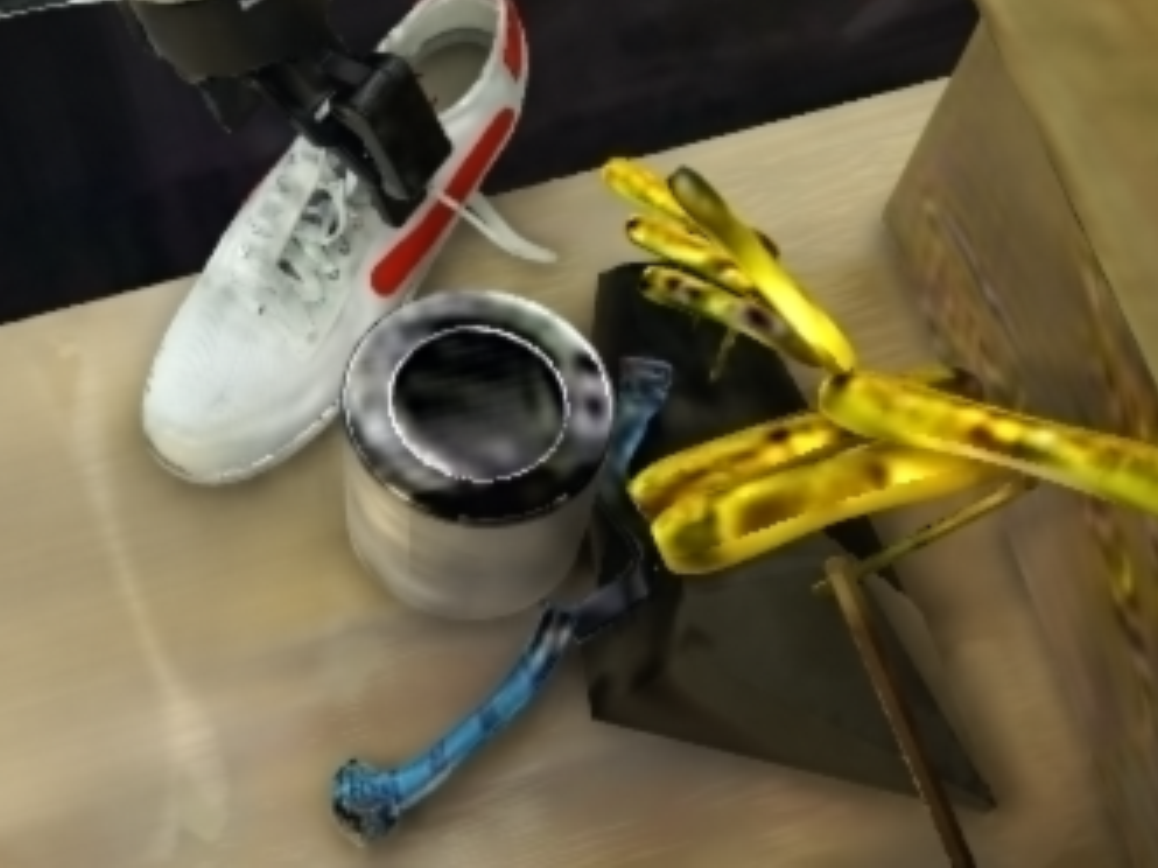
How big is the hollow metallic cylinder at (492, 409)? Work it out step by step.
Real size ≈ 10.0 cm
Edge pixels: (340, 409), (614, 409)
Size in pixels = 614 − 340 = 274 px
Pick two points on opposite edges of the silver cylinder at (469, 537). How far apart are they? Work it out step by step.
Real size ≈ 9.2 cm
Edge pixels: (347, 519), (577, 553)
Size in pixels = √((577 − 347)² + (553 − 519)²) = 232 px
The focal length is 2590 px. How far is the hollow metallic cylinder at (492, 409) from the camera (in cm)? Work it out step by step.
Depth = focal length × real size / size in pixels = 2590 × 10.0 / 274 = 94.5 cm
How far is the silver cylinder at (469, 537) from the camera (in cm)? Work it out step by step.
Depth = focal length × real size / size in pixels = 2590 × 9.2 / 232 = 102.7 cm
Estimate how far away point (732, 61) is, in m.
2.123
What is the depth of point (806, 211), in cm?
114.5
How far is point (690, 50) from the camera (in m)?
2.125
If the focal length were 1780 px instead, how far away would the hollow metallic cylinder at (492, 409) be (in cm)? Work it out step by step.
Depth = focal length × real size / size in pixels = 1780 × 10.0 / 274 = 65.0 cm
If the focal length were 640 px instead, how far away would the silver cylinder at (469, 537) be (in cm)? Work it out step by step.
Depth = focal length × real size / size in pixels = 640 × 9.2 / 232 = 25.4 cm
